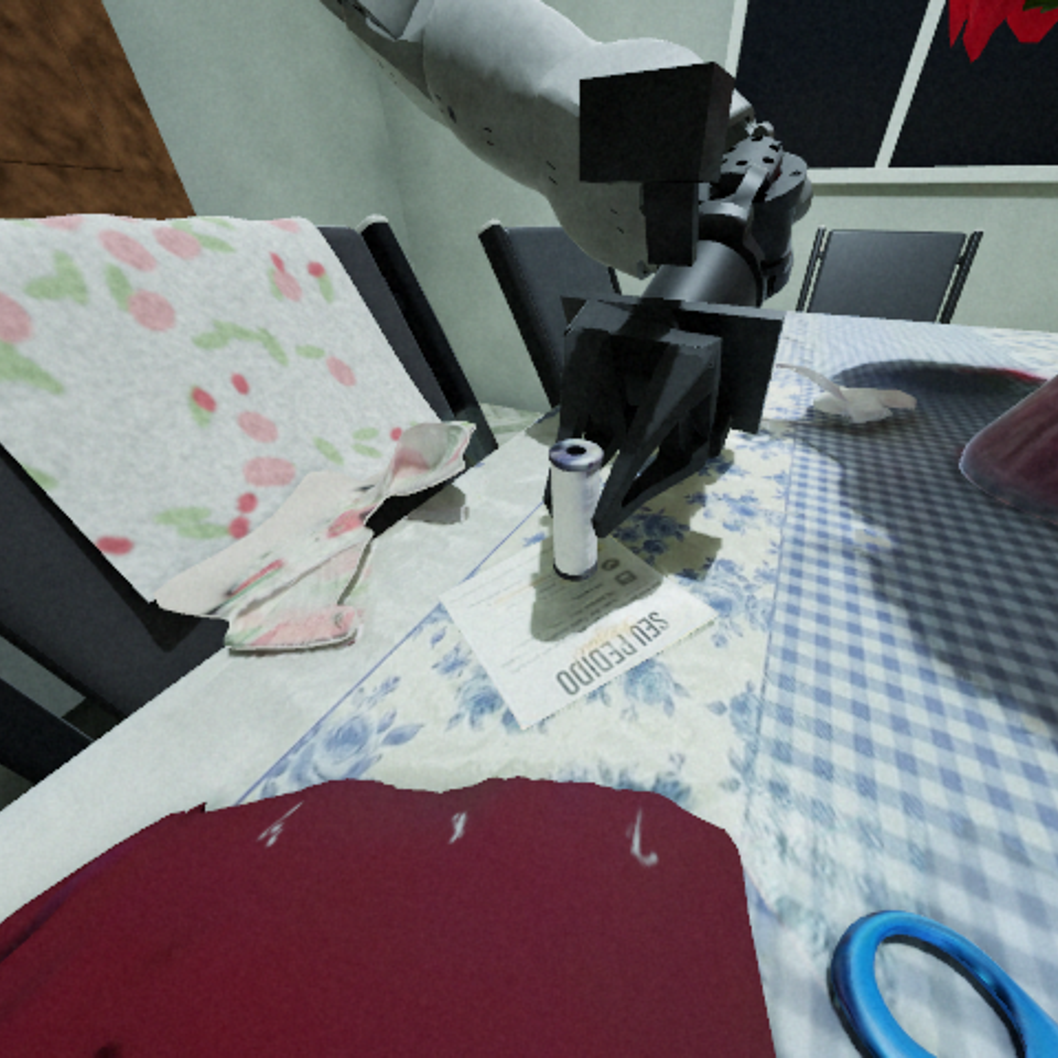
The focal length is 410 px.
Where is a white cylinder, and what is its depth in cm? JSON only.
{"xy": [574, 499], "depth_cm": 15.6}
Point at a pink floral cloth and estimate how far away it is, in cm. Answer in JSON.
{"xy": [126, 378], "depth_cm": 21.1}
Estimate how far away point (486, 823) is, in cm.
12.1
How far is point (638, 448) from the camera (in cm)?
16.1
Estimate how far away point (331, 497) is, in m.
0.268
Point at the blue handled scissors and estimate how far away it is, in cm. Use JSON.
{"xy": [1052, 1041], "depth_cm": 9.2}
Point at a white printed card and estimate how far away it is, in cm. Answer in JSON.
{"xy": [538, 635], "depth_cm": 18.7}
